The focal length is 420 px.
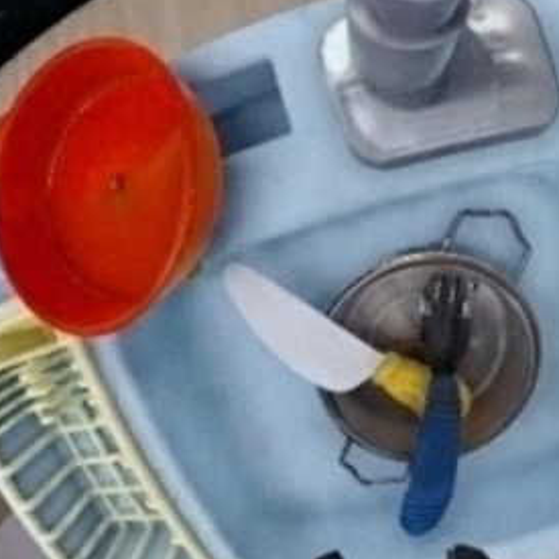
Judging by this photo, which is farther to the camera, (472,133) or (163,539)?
(163,539)

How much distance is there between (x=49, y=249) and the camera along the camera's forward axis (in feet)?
0.49

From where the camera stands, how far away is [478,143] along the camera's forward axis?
0.368ft

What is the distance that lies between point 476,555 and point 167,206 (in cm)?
15.1

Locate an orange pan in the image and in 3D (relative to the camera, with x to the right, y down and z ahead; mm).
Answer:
(94, 171), at (-70, -40, 143)

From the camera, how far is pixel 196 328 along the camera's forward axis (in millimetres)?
209

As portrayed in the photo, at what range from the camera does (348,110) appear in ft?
0.39

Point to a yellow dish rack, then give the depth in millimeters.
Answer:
(27, 340), 200 millimeters

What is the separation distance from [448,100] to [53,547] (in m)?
0.32

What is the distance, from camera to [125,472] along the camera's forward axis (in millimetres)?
247

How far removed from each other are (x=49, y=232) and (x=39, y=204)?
0.48 inches

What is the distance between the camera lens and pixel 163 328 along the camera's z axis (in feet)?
0.64

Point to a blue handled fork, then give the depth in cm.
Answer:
(444, 413), 15.8 cm

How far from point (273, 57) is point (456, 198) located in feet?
0.34

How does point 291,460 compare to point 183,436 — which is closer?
point 183,436

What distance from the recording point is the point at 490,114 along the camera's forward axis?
108 mm

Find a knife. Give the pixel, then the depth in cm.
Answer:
(287, 338), 16.4 cm

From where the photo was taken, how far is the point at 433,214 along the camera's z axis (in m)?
0.18

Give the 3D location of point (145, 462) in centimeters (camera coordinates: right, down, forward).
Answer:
(-6.4, 7.9, 17.0)

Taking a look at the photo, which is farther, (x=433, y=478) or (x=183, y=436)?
(x=183, y=436)

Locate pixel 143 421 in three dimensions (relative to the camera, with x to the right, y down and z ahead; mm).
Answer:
(-61, 59, 168)
